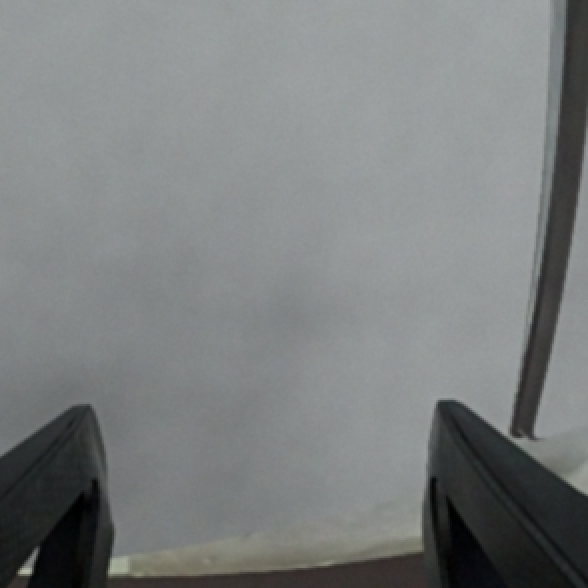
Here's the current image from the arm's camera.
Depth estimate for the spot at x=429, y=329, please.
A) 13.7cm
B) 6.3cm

A

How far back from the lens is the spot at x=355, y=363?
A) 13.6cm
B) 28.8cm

A

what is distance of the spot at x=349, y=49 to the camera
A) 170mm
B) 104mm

B

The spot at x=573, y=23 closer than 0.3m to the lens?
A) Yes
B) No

A

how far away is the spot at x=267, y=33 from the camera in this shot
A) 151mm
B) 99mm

B

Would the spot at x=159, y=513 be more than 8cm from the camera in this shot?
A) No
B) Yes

B

